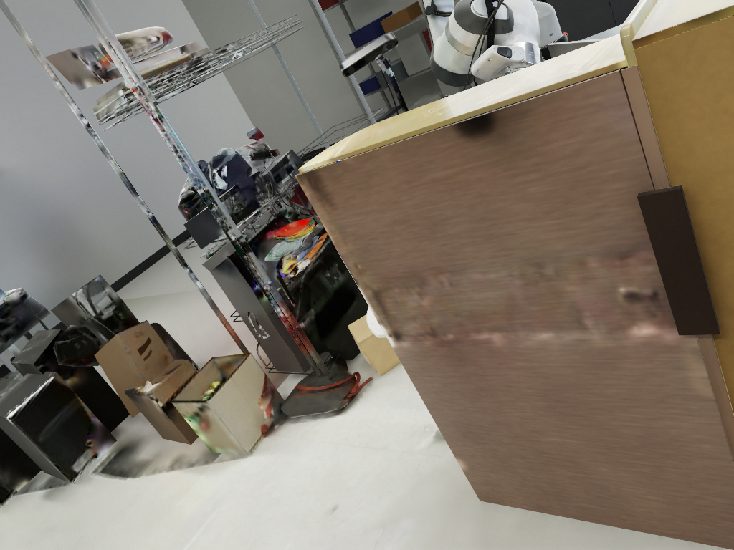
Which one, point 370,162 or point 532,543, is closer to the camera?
point 370,162

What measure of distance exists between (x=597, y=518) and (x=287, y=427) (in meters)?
1.249

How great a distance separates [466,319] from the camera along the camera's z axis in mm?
1107

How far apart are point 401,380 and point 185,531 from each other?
3.020ft

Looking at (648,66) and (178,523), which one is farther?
(178,523)

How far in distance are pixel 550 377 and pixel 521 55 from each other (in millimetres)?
597

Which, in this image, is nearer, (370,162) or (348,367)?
(370,162)

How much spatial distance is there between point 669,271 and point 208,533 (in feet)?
5.517

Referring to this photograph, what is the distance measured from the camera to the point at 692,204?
30.06 inches

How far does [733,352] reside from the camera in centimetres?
86.2

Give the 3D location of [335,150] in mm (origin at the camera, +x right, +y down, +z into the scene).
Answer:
(-63, -245, 1103)

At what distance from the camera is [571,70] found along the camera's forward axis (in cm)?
78.0

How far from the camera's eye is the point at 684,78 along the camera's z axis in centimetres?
68.1

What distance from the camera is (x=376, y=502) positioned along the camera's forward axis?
165.0 centimetres

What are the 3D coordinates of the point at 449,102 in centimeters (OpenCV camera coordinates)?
(14.3, -30.1, 98.1)

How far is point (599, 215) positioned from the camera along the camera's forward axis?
83.4 cm

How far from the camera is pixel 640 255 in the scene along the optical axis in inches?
33.02
